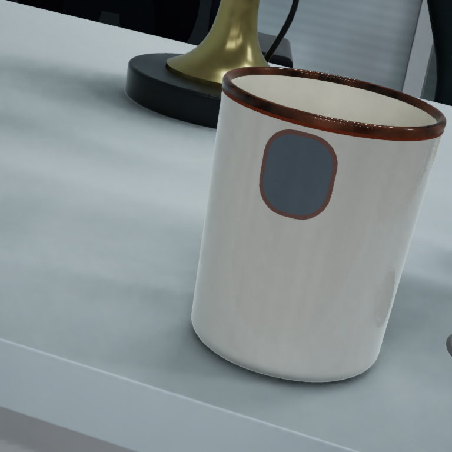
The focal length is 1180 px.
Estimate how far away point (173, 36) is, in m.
2.129
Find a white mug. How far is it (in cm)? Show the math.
Pixel: (311, 139)
Endpoints: (206, 206), (408, 246)
Span in the image = √((408 − 206)² + (246 − 206)²) = 206 px
Physical span ≈ 7.0 cm
Distance = focal length × physical span / span in the image = 1180 × 7.0 / 206 = 40.1 cm
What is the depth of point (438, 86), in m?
1.961
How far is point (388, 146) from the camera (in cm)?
37.4
